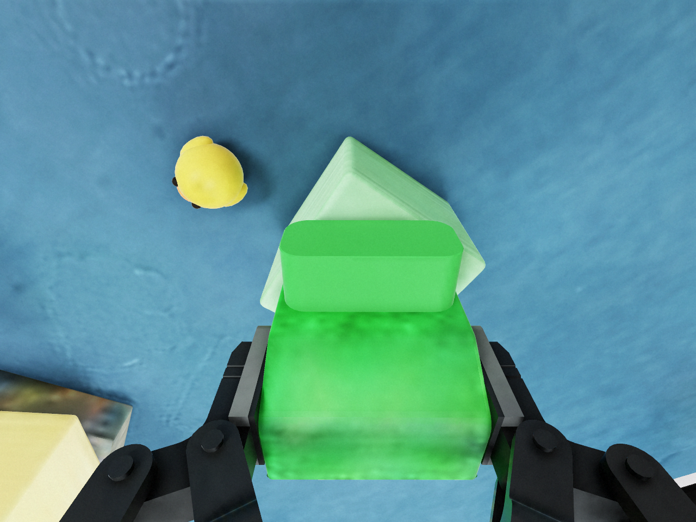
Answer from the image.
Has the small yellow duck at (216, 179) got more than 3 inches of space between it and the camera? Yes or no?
Yes
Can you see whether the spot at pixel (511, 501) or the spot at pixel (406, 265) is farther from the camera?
spot at pixel (406, 265)
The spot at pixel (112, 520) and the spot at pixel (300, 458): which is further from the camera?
spot at pixel (300, 458)
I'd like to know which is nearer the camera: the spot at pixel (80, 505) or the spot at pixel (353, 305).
spot at pixel (80, 505)
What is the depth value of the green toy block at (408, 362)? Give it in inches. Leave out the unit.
4.1
